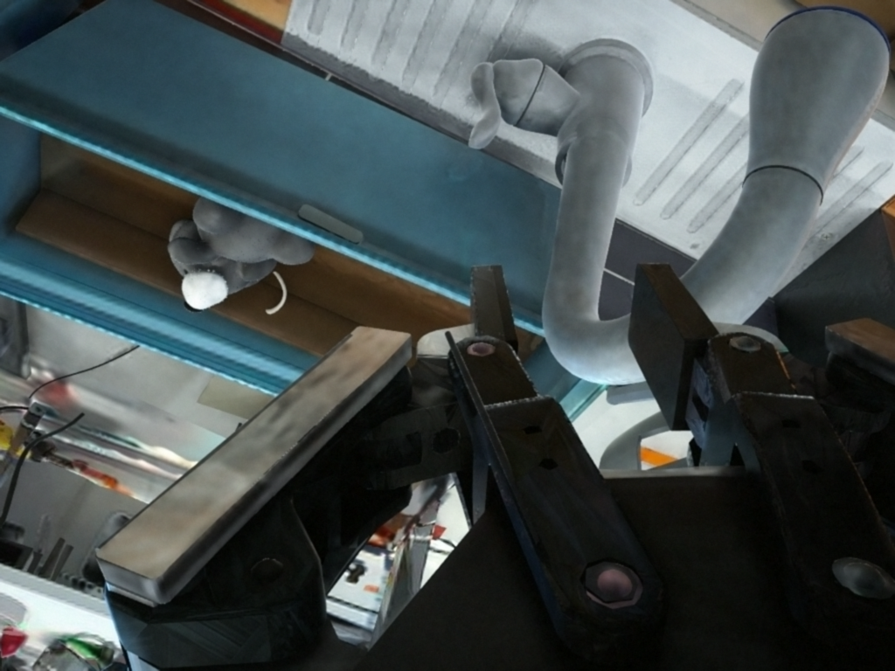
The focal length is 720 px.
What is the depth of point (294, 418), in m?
0.100
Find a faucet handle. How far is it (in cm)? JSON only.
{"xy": [501, 87], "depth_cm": 32.8}
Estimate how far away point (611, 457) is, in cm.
77.1
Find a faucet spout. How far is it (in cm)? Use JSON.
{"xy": [785, 180], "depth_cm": 18.6}
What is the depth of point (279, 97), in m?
0.316
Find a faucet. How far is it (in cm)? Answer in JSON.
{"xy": [603, 88], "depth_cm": 33.3}
